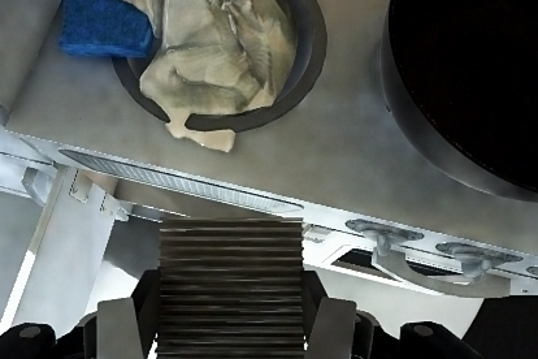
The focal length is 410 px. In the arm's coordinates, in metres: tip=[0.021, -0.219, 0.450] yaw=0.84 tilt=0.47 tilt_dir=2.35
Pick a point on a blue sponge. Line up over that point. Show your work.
Blue sponge: at (102, 11)
Spot straight below the gripper: (227, 293)
Offset right in the image ≈ -0.091 m
Offset up in the image ≈ 0.188 m
Image right, in the arm's axes = (cos(yaw), sin(yaw)) = (cos(0.84), sin(0.84)) = (0.667, 0.745)
Image up, in the arm's axes = (-sin(yaw), cos(yaw)) = (-0.745, 0.667)
Move = offset right · image right + offset up · image up = -0.091 · (0.667, 0.745) + 0.188 · (-0.745, 0.667) = (-0.201, 0.058) m
Goal = tip + move = (0.021, -0.219) + (-0.201, 0.058) = (-0.180, -0.161) m
Distance to move = √((-0.201)² + 0.058²) = 0.209 m
Lined up to begin with (within 0.02 m)? 0.209 ≥ 0.02, so no
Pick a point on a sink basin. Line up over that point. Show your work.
Sink basin: at (311, 65)
Spot straight below the gripper: (227, 293)
Offset right in the image ≈ 0.060 m
Offset up in the image ≈ 0.161 m
Image right, in the arm's axes = (cos(yaw), sin(yaw)) = (cos(0.84), sin(0.84)) = (0.667, 0.745)
Image up, in the arm's axes = (-sin(yaw), cos(yaw)) = (-0.745, 0.667)
Move = offset right · image right + offset up · image up = 0.060 · (0.667, 0.745) + 0.161 · (-0.745, 0.667) = (-0.080, 0.152) m
Goal = tip + move = (0.021, -0.219) + (-0.080, 0.152) = (-0.059, -0.067) m
Distance to move = √((-0.080)² + 0.152²) = 0.172 m
Lined up to begin with (within 0.02 m)? 0.172 ≥ 0.02, so no
